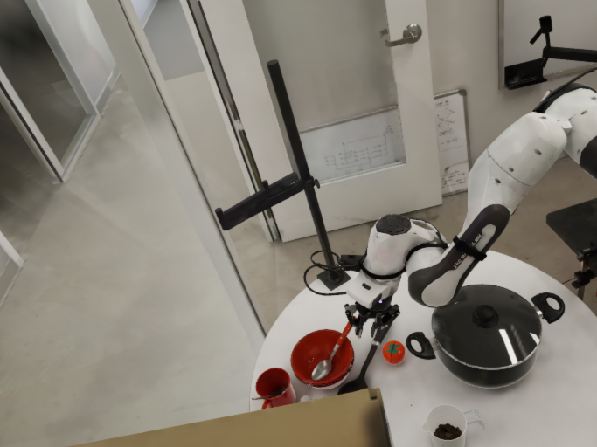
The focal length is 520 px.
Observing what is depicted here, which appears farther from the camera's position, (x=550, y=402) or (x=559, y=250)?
(x=559, y=250)

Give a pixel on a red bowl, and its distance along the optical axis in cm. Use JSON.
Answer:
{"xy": [306, 348], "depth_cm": 139.7}

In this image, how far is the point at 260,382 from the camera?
132.5 centimetres

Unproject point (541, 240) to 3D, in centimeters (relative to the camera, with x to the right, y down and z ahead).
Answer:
(117.5, 8.2, 251.5)

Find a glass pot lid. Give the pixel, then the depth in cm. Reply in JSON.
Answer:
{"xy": [511, 331], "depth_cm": 118.3}

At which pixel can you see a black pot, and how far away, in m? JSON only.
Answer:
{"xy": [482, 374], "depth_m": 1.170}

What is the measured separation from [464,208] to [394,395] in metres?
1.746

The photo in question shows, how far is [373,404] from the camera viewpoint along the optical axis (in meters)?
0.512

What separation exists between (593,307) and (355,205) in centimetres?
122.0

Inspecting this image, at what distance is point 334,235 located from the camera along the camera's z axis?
9.518 feet

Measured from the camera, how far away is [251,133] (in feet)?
8.213

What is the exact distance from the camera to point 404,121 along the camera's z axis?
253.7cm

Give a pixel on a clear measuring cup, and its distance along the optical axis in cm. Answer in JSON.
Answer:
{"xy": [447, 414], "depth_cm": 116.3}

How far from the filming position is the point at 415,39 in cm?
221.9

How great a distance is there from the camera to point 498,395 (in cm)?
122.0

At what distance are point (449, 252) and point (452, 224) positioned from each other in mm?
1828

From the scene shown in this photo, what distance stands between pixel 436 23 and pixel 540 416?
6.039 feet

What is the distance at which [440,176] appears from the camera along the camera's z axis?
2.862 metres

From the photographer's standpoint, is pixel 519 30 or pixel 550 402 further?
pixel 519 30

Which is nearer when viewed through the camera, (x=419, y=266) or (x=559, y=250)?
(x=419, y=266)

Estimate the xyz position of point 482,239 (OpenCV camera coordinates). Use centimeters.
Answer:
(34.1, 3.0, 96.7)
